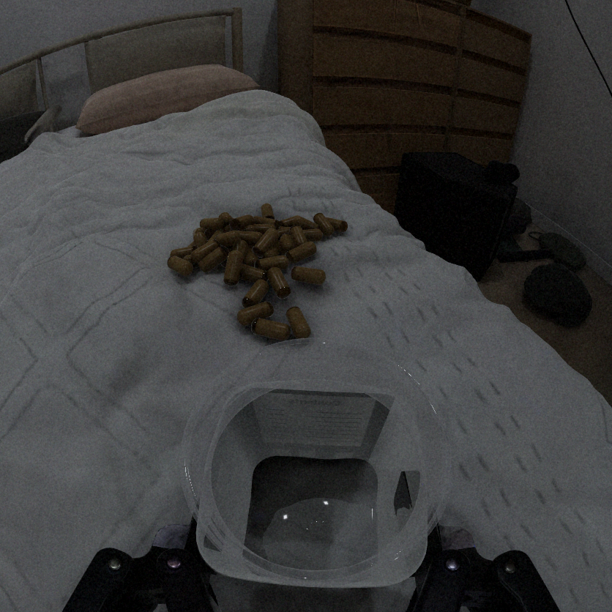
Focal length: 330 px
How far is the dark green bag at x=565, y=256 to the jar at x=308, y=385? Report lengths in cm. around 199.1 cm
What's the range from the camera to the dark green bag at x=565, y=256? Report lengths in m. around 1.435 m
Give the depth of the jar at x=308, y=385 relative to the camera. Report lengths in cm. around 11.1 cm
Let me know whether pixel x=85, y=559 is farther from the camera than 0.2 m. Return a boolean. false
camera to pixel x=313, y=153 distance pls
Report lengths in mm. around 487 mm
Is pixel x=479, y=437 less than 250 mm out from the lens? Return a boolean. true
